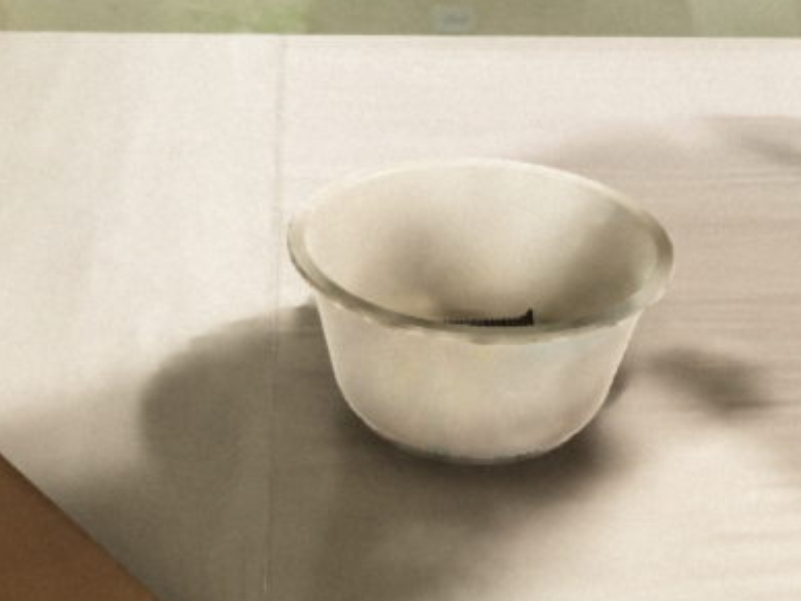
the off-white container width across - 7.1cm
